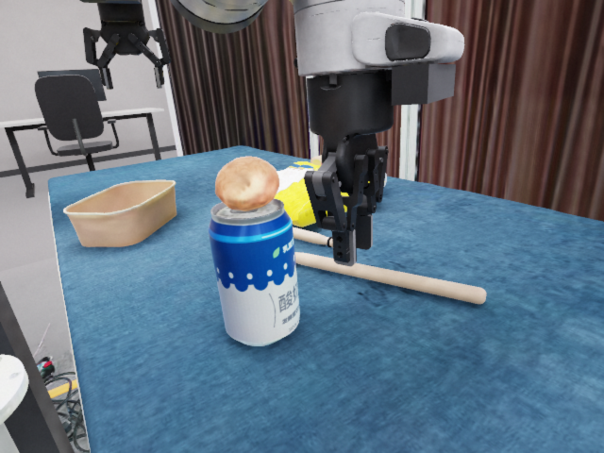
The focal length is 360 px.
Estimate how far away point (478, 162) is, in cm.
78.4
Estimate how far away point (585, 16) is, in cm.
61.1
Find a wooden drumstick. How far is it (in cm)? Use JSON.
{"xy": [302, 233], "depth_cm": 48.4}
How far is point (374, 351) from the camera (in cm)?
28.4
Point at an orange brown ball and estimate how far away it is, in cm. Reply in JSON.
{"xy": [244, 182], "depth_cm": 25.3}
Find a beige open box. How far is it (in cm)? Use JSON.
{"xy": [95, 217], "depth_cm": 49.6}
